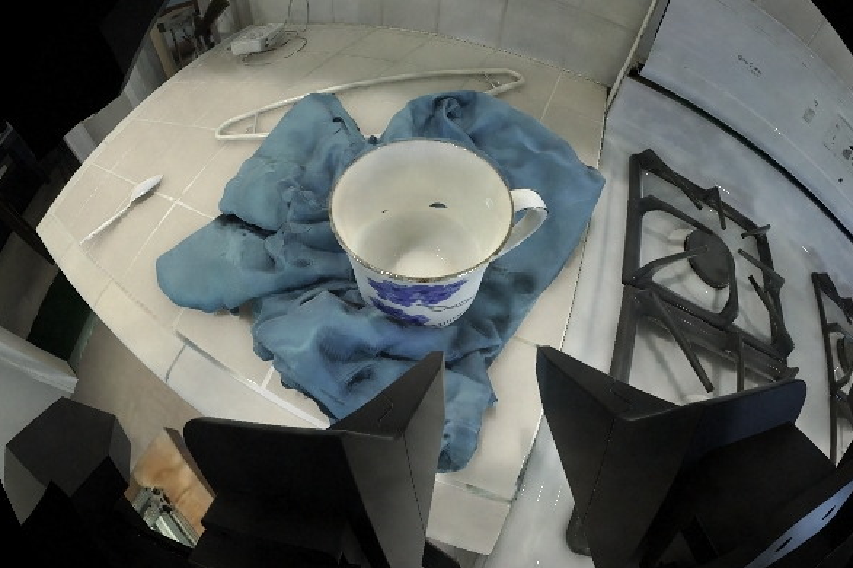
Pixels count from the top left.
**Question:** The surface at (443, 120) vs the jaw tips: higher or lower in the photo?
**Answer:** higher

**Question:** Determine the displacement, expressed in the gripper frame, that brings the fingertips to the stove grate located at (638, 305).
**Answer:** right: 5.8 inches, down: 1.5 inches and forward: 6.3 inches

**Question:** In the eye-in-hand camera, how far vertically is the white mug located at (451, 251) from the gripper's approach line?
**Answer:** up: 0.3 inches

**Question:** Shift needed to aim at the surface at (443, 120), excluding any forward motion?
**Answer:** left: 1.0 inches and up: 4.9 inches

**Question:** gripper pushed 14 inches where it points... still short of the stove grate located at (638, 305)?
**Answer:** nope

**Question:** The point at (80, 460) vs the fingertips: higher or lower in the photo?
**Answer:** lower

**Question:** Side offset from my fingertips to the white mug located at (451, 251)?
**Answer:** left: 0.6 inches

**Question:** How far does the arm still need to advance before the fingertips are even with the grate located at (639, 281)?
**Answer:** about 6.9 inches

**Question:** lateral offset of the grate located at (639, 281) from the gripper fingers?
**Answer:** right: 6.1 inches

